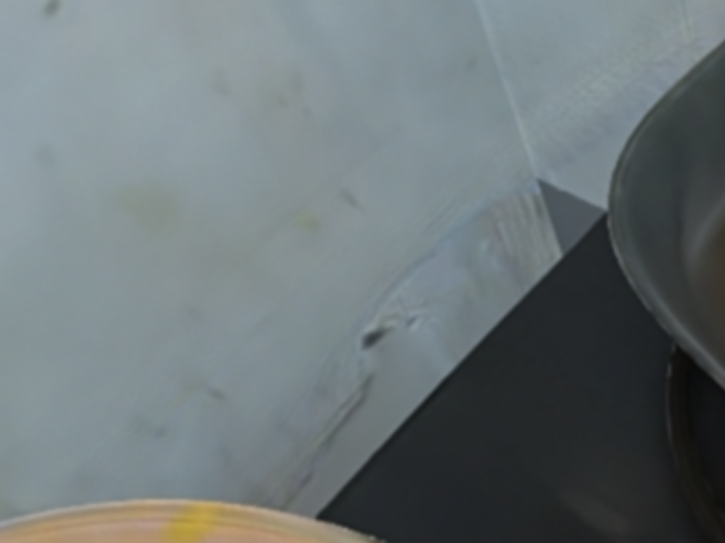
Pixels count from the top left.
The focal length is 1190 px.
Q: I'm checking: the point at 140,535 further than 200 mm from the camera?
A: Yes
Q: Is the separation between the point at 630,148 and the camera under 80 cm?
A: Yes
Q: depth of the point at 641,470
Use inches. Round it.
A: About 15 in from the camera.
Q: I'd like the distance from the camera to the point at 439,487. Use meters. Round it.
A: Estimated at 0.41 m.
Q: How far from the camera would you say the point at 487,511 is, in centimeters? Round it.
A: It's about 39 cm away.
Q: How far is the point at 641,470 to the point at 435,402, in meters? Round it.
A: Looks like 0.08 m.
